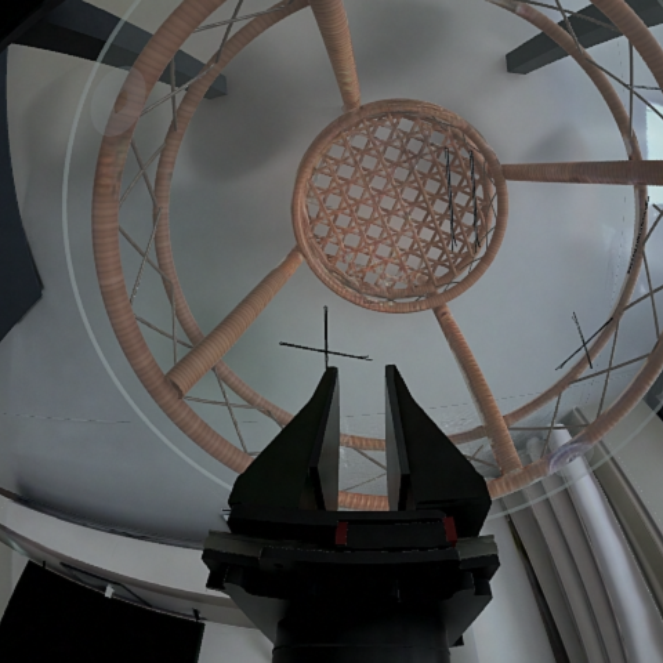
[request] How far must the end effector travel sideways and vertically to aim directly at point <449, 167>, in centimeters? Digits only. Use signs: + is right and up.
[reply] (4.4, 10.1)
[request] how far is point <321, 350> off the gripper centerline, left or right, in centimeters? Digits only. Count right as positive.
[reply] -2.6
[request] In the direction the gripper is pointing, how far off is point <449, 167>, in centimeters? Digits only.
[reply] 4.7
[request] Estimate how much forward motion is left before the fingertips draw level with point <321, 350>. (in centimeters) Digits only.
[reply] 4.6
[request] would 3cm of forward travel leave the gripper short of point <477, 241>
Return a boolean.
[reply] true
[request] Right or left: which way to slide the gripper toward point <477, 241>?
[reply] right
